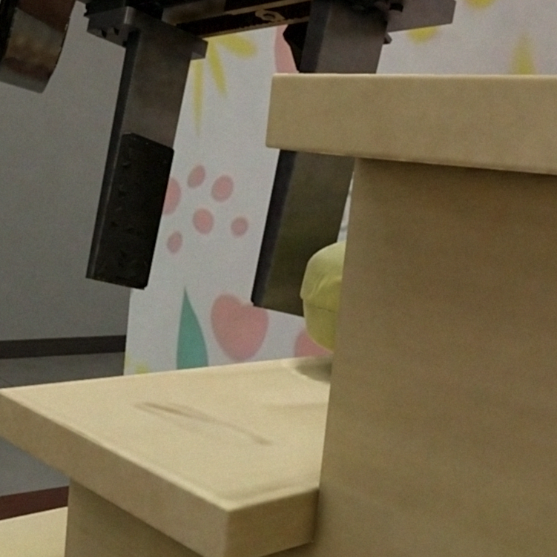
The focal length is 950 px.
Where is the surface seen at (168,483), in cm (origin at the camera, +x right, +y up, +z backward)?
(-1.7, -3.1, -14.2)

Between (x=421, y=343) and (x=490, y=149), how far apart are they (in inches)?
1.49

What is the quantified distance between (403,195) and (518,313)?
2.4cm

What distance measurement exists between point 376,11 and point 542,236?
16.5cm

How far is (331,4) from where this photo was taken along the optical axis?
10.35 inches

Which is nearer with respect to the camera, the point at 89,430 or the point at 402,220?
the point at 402,220

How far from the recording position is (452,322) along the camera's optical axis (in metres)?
0.13

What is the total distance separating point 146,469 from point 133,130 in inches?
8.04

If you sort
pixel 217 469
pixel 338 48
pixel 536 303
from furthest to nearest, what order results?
pixel 338 48 > pixel 217 469 > pixel 536 303

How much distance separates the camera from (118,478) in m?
0.15

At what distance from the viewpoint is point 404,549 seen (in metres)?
0.14

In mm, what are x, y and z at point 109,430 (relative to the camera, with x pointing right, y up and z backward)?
(-29, -26, -162)

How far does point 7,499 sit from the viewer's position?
569 mm

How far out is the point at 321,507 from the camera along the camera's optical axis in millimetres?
146

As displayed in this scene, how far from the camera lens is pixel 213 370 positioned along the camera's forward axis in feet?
0.70

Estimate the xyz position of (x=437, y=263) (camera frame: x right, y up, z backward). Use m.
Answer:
(0.021, 0.002, -0.130)

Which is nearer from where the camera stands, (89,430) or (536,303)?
(536,303)

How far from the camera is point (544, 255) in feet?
0.39

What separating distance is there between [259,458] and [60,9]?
374 mm

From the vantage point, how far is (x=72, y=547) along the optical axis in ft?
0.64

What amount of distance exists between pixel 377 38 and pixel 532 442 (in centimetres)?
18.0

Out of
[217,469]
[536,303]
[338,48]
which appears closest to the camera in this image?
[536,303]
